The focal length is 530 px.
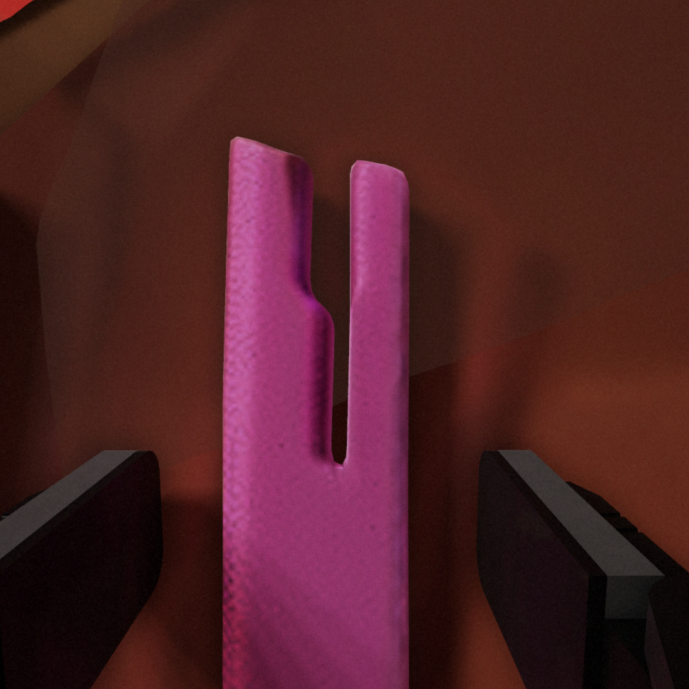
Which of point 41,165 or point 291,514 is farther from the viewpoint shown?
point 41,165

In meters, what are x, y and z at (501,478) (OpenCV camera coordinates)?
(0.021, 0.018, 0.071)

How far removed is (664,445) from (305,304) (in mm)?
64

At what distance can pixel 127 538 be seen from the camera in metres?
0.07

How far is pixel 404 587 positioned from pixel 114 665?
4.7cm

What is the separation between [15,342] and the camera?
0.306 ft

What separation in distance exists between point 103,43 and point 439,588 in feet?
0.38

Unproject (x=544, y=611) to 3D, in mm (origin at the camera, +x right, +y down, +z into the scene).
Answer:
(21, 28, 56)

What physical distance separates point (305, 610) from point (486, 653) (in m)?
0.03

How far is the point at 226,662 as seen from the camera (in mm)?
76

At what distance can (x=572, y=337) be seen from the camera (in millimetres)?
92

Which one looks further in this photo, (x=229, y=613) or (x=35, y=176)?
(x=35, y=176)

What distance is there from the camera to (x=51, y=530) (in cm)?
5.5

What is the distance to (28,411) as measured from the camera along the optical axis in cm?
9.1

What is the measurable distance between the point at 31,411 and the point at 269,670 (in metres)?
0.06

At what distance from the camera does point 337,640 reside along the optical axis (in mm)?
76

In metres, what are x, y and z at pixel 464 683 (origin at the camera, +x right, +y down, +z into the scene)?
(0.019, 0.053, 0.083)

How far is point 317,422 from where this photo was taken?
81 mm

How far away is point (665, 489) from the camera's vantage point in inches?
3.45

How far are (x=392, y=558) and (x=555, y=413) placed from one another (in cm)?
3.7

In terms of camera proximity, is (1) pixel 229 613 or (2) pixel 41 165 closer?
(1) pixel 229 613
